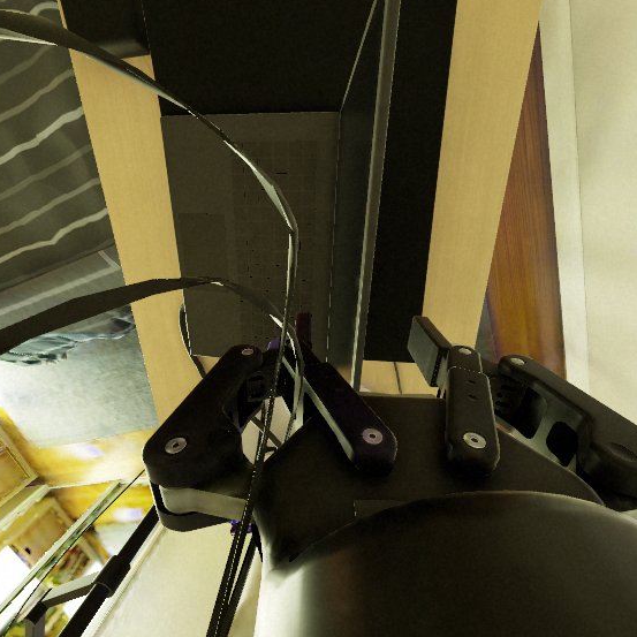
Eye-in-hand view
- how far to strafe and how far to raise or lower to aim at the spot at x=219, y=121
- 142 mm to the left; 148 mm up
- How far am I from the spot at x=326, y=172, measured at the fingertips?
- 265 mm
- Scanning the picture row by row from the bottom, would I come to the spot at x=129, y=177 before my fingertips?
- no
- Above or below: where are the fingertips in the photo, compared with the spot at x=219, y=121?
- below
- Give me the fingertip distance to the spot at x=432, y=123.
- 305 mm
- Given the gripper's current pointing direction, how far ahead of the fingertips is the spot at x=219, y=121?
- 274 mm
